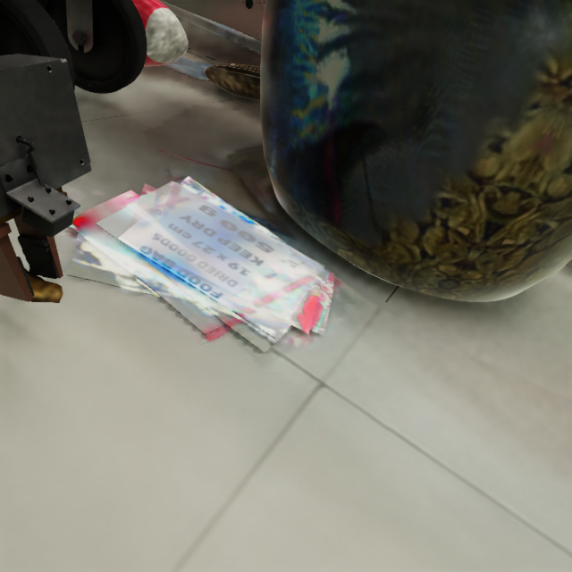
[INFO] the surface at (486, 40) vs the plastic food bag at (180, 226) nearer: The surface at (486, 40)
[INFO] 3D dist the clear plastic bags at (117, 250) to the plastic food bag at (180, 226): 86 millimetres
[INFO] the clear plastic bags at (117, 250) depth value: 476 millimetres
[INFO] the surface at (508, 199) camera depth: 410 millimetres
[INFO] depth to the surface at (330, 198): 496 millimetres
